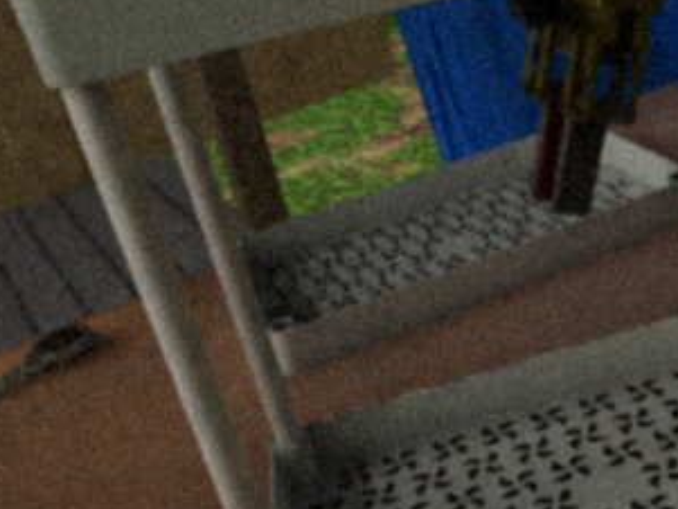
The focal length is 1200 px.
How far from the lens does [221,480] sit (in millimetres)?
392

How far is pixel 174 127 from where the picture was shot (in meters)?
0.50

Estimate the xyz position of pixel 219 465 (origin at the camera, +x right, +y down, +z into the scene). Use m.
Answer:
(-0.037, 0.066, 0.389)

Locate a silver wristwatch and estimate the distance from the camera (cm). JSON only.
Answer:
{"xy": [48, 354], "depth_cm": 76.9}

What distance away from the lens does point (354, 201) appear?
0.84 m

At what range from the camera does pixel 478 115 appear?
147.5cm

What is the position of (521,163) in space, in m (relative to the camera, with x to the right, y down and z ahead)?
(0.133, -0.067, 0.865)

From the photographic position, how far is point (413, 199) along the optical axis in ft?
2.79

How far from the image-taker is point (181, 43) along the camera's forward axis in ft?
1.09

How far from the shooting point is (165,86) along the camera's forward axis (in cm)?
49.2

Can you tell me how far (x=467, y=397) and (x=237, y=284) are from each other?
12.7cm

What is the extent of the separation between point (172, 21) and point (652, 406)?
1.044ft

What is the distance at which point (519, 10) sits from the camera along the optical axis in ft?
2.12

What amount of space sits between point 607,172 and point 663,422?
0.32m

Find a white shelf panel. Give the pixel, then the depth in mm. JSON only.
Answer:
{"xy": [487, 278], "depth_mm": 698}

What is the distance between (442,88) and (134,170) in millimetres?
1216
